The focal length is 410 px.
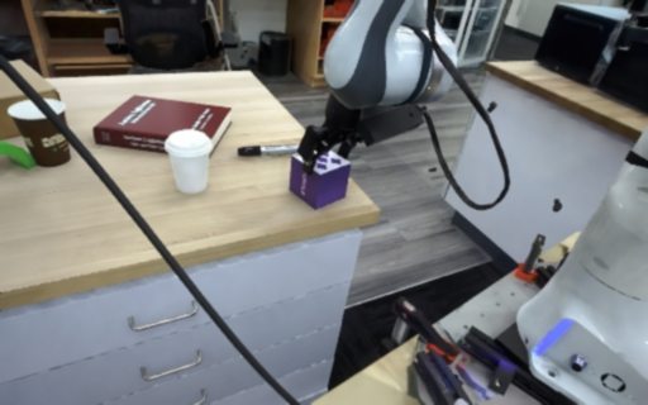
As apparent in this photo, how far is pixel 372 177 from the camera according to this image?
102.21 inches

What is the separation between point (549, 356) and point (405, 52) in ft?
1.348

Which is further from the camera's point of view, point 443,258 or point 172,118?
point 443,258

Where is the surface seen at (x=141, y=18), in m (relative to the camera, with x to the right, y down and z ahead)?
(-0.931, -0.937, 2.071)

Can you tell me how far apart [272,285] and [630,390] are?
1.816ft

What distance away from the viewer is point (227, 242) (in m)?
0.671

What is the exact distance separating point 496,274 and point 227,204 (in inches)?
64.92

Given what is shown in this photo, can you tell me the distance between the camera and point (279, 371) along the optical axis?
97.7 centimetres

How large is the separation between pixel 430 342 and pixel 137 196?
1.827ft

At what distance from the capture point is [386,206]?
7.710 ft

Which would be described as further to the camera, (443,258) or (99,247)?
(443,258)

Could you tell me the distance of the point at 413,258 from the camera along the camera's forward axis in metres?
2.012

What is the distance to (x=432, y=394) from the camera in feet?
1.609

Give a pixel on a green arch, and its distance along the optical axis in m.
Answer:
(17,157), 0.740 m

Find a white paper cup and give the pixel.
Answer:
(191, 182)

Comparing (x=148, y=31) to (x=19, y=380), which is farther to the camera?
(x=148, y=31)

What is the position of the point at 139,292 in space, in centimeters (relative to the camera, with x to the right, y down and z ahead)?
(-29.3, 14.4, 64.8)

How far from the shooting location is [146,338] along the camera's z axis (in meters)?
0.713

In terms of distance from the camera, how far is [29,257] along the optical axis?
1.949 feet
